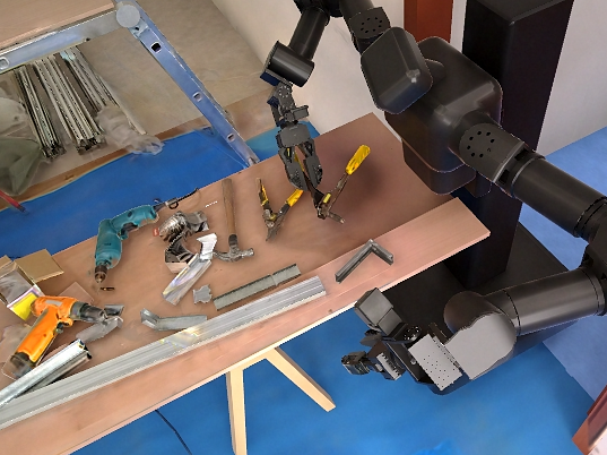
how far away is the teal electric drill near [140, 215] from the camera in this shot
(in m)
Looks like 1.56 metres.
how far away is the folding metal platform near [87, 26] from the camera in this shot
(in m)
Looks like 1.89 metres.
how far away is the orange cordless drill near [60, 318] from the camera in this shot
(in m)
Looks like 1.37 metres.
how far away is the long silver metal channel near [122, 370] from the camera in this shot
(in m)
Looks like 1.27 metres.
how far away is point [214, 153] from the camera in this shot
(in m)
Looks like 2.82 metres.
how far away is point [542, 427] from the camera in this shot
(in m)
Looks like 1.76 metres.
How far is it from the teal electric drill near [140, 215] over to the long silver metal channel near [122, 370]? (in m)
Around 0.47 metres, point to point.
